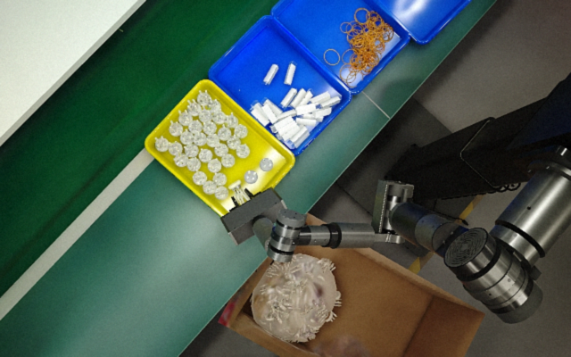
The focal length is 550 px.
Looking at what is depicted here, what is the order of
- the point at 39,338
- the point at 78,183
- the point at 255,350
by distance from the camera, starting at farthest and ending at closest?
1. the point at 255,350
2. the point at 78,183
3. the point at 39,338

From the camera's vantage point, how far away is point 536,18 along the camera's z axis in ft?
7.827

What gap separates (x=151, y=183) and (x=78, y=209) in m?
0.248

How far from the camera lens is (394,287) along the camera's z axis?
1959 mm

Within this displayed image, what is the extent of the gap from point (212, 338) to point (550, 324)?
4.560 feet

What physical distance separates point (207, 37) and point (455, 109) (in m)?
1.192

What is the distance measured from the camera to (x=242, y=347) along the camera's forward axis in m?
2.167

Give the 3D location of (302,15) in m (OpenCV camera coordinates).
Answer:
(0.049, -0.456, 1.533)

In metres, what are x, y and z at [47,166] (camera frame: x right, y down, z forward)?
(-0.669, -0.034, 1.542)

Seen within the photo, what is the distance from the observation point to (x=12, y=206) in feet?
5.004

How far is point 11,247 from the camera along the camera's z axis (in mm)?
1516

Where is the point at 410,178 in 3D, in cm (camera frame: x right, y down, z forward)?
(46.5, 0.2, 203.3)

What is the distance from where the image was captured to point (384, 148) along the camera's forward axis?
7.380 ft

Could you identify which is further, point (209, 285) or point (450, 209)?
point (450, 209)

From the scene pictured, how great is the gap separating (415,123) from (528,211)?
133.9 cm

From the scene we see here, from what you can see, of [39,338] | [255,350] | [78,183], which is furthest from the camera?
[255,350]

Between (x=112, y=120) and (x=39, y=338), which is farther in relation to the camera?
(x=112, y=120)

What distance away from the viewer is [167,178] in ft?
4.813

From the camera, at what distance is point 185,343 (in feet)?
4.706

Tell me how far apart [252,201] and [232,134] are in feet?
0.727

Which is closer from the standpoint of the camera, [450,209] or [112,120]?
[112,120]

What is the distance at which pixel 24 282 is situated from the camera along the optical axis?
1.415 meters

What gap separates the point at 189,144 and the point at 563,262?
1734mm
